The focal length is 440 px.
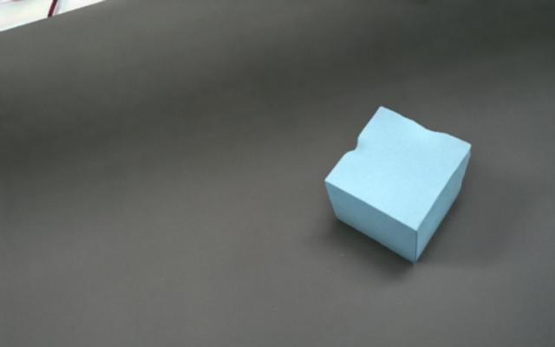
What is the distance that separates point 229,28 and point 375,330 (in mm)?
303

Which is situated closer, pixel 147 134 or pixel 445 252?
pixel 445 252

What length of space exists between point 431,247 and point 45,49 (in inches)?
17.42

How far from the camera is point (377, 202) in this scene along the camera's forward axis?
242 mm

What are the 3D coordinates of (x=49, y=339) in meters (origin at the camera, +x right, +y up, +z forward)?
(-0.163, -0.119, 0.314)

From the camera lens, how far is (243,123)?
365 millimetres

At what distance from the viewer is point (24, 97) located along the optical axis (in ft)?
1.475

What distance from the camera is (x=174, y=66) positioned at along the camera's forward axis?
41.8cm

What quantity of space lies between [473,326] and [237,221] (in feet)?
0.550

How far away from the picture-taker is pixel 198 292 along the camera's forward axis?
30.4 cm

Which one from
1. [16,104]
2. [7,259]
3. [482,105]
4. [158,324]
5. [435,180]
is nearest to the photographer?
[435,180]

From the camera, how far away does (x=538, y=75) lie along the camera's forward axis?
0.321m

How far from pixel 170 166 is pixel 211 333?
0.462 feet

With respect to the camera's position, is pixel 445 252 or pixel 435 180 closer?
pixel 435 180

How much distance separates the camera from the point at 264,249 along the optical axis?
308 millimetres

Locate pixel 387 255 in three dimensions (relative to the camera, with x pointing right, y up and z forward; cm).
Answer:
(7.1, -5.3, 28.5)

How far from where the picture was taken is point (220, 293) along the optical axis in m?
0.300
